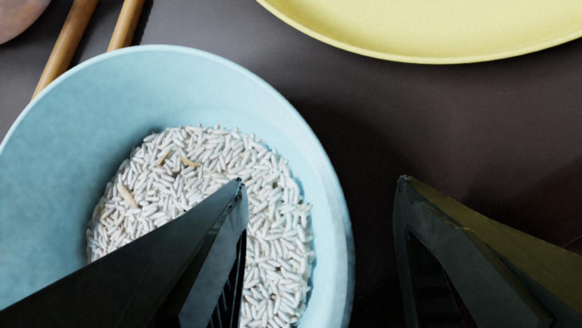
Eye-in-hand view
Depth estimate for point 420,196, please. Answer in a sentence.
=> I'd estimate 8.0 cm.
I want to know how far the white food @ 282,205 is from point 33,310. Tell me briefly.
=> About 10.3 cm apart.
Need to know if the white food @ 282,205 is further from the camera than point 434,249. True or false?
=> true
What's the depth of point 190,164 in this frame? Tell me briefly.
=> Roughly 14.4 cm.
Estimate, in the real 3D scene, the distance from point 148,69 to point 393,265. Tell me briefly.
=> Straight line: 10.6 cm.
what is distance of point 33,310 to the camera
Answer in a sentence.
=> It's 4.0 cm away.
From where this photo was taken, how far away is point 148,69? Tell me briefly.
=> About 12.0 cm.
